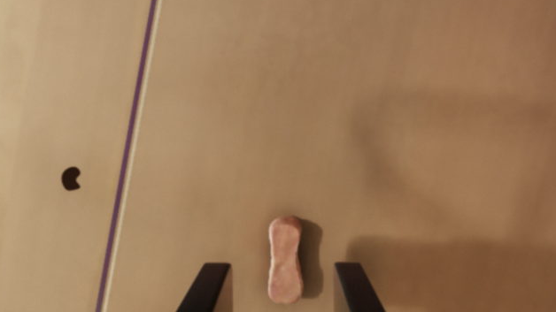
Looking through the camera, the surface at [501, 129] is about 14 cm away.
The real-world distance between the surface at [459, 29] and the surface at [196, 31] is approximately 9 cm.
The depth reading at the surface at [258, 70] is 14 cm.
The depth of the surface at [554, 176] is 14 cm.
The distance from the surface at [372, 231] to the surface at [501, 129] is 6 cm.
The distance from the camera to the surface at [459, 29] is 14 cm.
